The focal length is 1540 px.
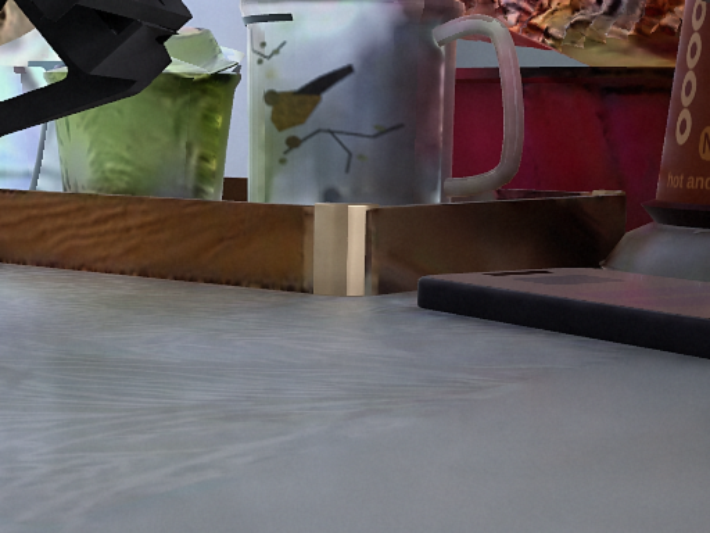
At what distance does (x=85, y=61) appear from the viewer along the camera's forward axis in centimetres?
43.4

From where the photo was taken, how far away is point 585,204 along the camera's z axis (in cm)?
60.9

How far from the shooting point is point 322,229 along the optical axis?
503mm

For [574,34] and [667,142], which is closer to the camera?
[667,142]

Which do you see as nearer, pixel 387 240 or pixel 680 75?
pixel 387 240

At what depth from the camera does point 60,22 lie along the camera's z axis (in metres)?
0.433

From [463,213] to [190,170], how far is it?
0.111 metres

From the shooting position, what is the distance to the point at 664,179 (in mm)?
595

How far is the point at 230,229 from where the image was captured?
53.0cm

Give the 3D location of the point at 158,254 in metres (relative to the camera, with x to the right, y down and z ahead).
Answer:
(-0.071, -0.004, 0.553)

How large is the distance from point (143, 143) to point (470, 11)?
0.203 m

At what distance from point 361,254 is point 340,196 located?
114 millimetres

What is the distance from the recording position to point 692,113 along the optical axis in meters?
0.578

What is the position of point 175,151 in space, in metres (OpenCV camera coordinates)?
(-0.068, -0.043, 0.580)

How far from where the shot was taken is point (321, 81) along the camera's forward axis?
2.001 ft

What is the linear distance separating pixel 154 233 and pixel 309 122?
0.092 meters

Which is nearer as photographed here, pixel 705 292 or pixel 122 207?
pixel 705 292
